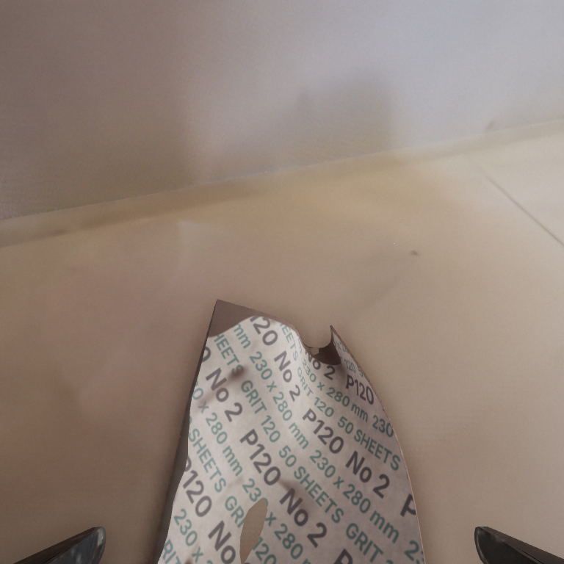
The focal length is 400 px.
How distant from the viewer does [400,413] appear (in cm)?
19.1

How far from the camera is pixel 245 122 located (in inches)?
10.08

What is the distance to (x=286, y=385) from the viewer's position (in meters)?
0.18

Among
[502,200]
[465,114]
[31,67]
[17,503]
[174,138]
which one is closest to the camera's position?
[17,503]

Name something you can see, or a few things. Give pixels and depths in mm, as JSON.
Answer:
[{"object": "curled sandpaper", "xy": [242, 389], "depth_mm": 172}]

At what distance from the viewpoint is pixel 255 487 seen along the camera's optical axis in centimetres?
16.4

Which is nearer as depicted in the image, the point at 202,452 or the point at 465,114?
the point at 202,452

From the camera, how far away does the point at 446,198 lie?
0.30 meters

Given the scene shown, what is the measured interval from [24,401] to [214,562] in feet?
0.34

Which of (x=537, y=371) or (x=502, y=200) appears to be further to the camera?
(x=502, y=200)

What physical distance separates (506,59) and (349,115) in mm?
137

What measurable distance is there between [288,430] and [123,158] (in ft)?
0.59

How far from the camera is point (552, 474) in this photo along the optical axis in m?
0.18

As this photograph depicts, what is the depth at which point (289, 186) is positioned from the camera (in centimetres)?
28.8

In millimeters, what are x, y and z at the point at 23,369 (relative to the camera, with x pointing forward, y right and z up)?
(183, -117, -40)

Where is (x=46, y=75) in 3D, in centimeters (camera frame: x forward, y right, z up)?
(19.3, -11.2, 9.8)

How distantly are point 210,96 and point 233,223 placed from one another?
2.94 inches

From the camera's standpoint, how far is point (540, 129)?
1.265 ft
